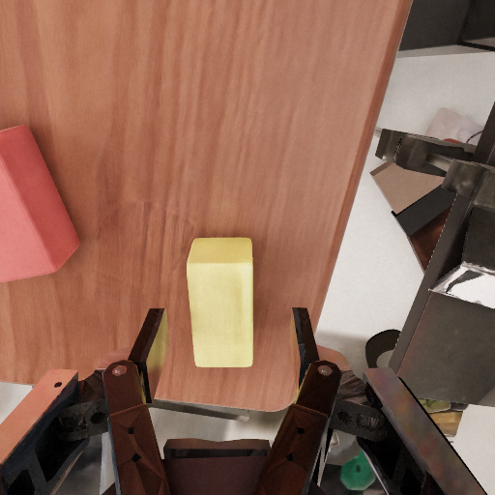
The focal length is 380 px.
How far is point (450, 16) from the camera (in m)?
0.438
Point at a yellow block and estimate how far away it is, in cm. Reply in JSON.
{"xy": [228, 275], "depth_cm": 16.8}
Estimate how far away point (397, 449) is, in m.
0.124
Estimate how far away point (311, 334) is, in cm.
15.4
